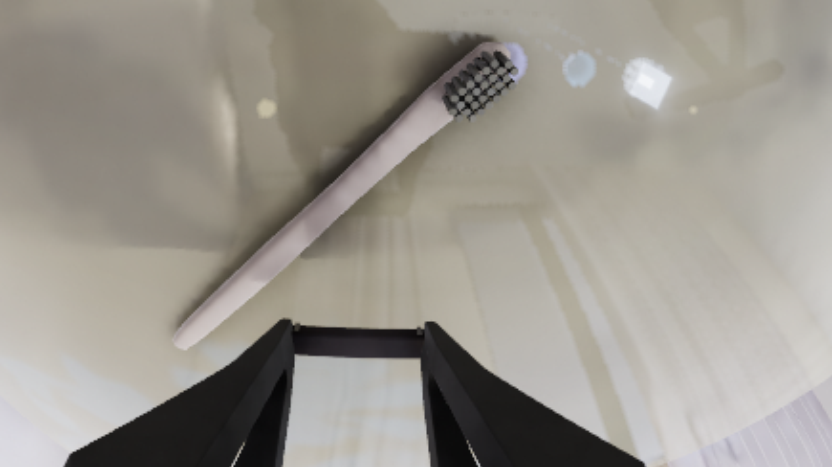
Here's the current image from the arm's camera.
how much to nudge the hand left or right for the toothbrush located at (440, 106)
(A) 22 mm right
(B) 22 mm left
A
